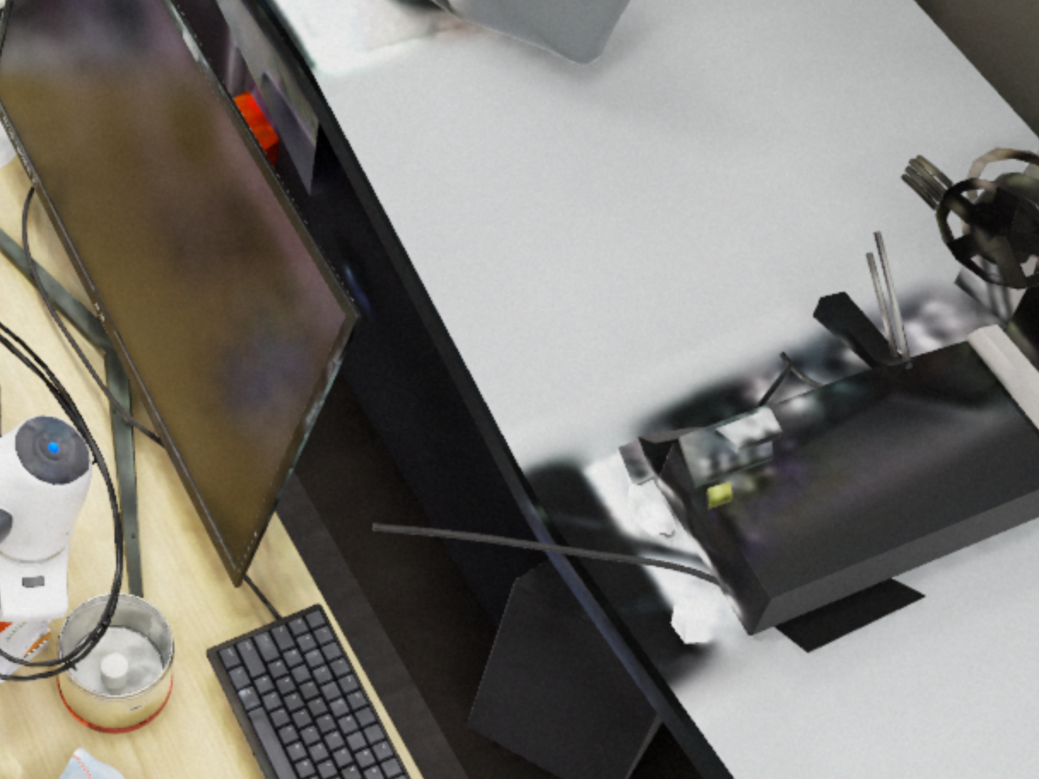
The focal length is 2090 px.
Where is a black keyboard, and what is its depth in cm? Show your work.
Position in the image: (301, 728)
Edges: (251, 753), (367, 695)
Apparent size = √((367 − 251)² + (753 − 695)²) = 130 px
True size ≈ 12.7 cm
Distance from the camera = focal length × true size ÷ apparent size = 2090 × 12.7 ÷ 130 = 204.2 cm
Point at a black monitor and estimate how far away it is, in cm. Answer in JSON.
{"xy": [214, 351], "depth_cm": 207.4}
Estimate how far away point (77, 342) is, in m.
2.378
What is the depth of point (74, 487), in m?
1.835
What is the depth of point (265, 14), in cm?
277.5
